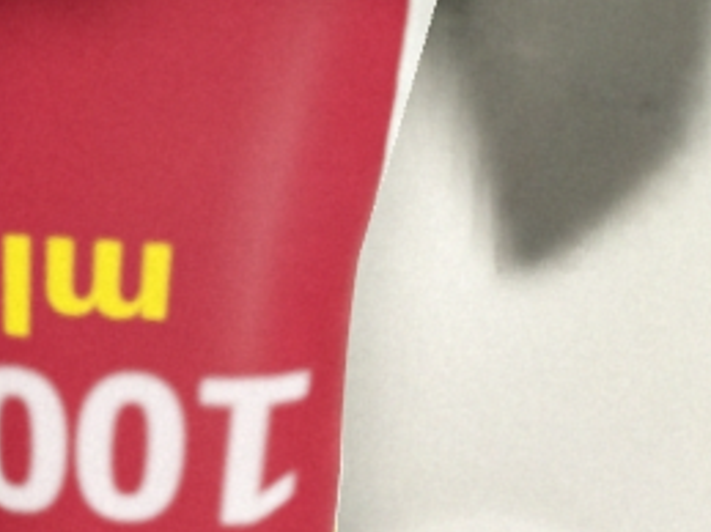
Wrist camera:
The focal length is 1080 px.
The real-world distance between the surface at (168, 28) and the surface at (369, 64) is approximately 1.9 cm.
The real-world distance between the surface at (34, 152) and the surface at (26, 187) is approximately 0.4 cm.
The real-world distance between the surface at (50, 407) and the surface at (163, 23) is approximately 4.0 cm.
The photo places the surface at (50, 407) at a depth of 10.7 cm.
In this image, the depth of the surface at (34, 152) is roughly 9.8 cm.
